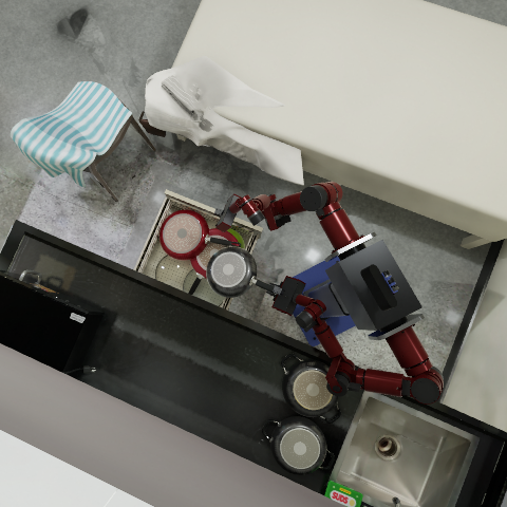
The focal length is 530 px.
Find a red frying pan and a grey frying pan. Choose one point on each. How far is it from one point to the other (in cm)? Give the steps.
Red frying pan: at (184, 226), depth ≈ 268.9 cm
Grey frying pan: at (236, 265), depth ≈ 234.8 cm
Difference in the image plane ≈ 29.7 cm
Depth difference = 268.9 - 234.8 = 34.1 cm
Distance = √(difference in the image plane² + depth difference²) = √(29.7² + 34.1²) = 45.2 cm
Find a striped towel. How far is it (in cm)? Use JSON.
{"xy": [74, 135], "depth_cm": 280.9}
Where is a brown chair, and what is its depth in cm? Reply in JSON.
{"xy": [139, 131], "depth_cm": 311.3}
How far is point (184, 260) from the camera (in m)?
2.69
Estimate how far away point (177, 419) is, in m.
2.31
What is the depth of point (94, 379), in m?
2.38
